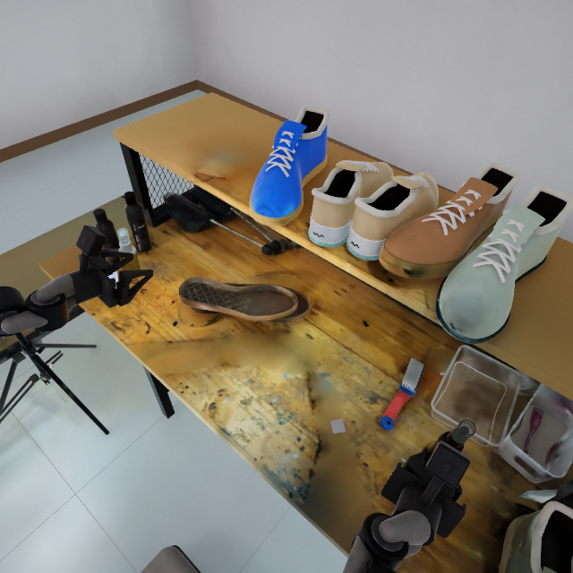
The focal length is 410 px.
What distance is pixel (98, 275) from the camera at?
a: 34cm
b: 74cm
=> b
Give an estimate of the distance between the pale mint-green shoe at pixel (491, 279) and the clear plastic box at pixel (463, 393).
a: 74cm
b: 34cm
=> b
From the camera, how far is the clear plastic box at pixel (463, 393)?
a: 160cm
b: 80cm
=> b
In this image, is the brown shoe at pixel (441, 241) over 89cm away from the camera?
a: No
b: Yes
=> a
